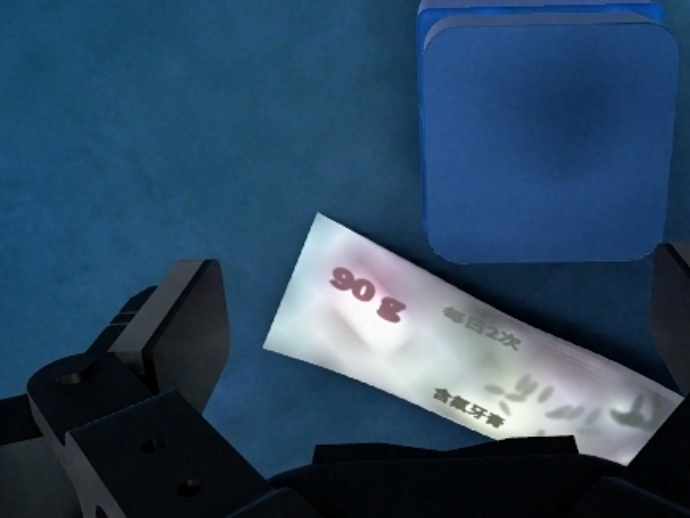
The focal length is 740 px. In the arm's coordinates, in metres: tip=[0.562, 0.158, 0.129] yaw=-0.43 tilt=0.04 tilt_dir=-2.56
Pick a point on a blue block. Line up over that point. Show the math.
Blue block: at (560, 182)
Going straight down, the gripper lands at: (439, 219)
Error right in the picture ≈ 0.030 m
Error up in the picture ≈ 0.009 m
Picture right, in the arm's axes = (cos(yaw), sin(yaw)) = (cos(-0.43), sin(-0.43)) = (0.909, -0.417)
Picture up, in the arm's axes = (-sin(yaw), cos(yaw)) = (0.417, 0.909)
Move = error right · picture right + error up · picture up = 0.030 · (0.909, -0.417) + 0.009 · (0.417, 0.909) = (0.031, -0.004) m
Target = tip + move = (0.562, 0.158) + (0.031, -0.004) = (0.593, 0.154) m
Distance to move = √(0.031² + (-0.004)²) = 0.031 m
Already lined up (within 0.02 m)? 0.031 ≥ 0.02, so no
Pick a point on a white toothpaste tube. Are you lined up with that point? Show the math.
White toothpaste tube: at (400, 340)
Going straight down, the gripper lands at: (439, 219)
Error right in the picture ≈ -0.015 m
Error up in the picture ≈ -0.060 m
Picture right, in the arm's axes = (cos(yaw), sin(yaw)) = (cos(-0.43), sin(-0.43)) = (0.909, -0.417)
Picture up, in the arm's axes = (-sin(yaw), cos(yaw)) = (0.417, 0.909)
Move = error right · picture right + error up · picture up = -0.015 · (0.909, -0.417) + (-0.060) · (0.417, 0.909) = (-0.039, -0.048) m
Target = tip + move = (0.562, 0.158) + (-0.039, -0.048) = (0.523, 0.110) m
Distance to move = √((-0.039)² + (-0.048)²) = 0.062 m
Lined up (within 0.02 m)? 0.062 ≥ 0.02, so no
